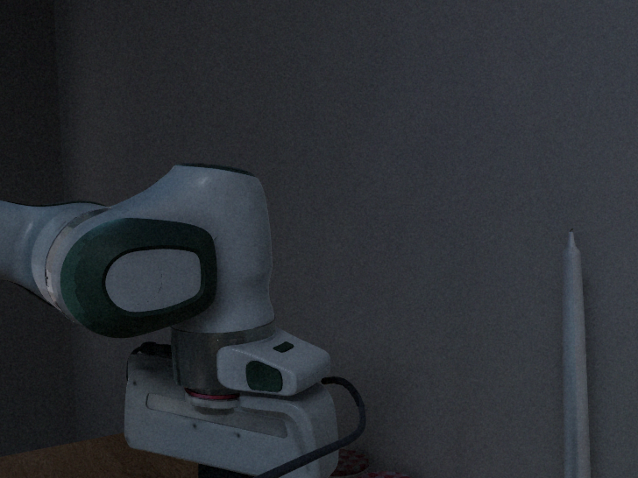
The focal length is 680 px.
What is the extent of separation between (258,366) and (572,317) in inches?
11.41

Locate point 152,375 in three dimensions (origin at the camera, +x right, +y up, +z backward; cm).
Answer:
(-14.6, -11.9, -59.7)

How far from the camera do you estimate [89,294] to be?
468mm

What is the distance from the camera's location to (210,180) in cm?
52.2

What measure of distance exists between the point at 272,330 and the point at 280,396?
5.6cm

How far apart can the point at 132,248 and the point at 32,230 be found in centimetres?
13.6

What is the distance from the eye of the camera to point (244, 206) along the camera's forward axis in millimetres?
533

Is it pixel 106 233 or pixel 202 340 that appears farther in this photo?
pixel 202 340

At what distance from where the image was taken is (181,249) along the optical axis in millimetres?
492

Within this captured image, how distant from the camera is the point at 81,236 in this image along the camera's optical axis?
476 millimetres

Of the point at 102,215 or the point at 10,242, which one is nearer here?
the point at 102,215

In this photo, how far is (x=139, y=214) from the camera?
496 millimetres

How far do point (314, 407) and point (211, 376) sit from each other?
3.32 inches

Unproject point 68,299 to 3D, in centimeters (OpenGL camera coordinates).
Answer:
(-17.3, -4.2, -47.2)

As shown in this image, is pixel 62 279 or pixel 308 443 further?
pixel 308 443

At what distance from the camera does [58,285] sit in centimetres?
47.8

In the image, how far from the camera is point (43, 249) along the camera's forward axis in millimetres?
521
